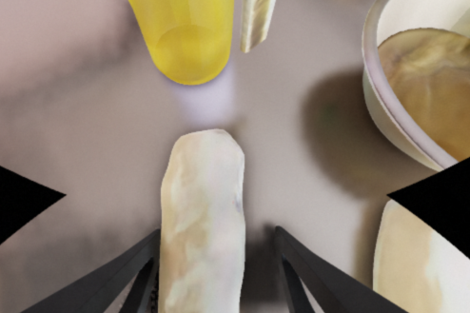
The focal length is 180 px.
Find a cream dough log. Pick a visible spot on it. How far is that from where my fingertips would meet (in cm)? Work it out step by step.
Where the fingertips would meet: pixel (218, 236), depth ~ 11.5 cm
Cream dough log: pixel (200, 207), depth ~ 9.9 cm
Forward = object depth - fingertip depth = 9.9 - 11.5 = -1.6 cm
Right of the fingertips ~ -0.9 cm
Down from the fingertips ~ -2.4 cm
Straight-line distance = sqrt(forward**2 + right**2 + down**2) = sqrt((-1.6)**2 + (-0.9)**2 + (-2.4)**2) = 3.0 cm
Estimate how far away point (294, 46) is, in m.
0.168
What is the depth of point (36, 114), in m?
0.145
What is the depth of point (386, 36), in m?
0.139
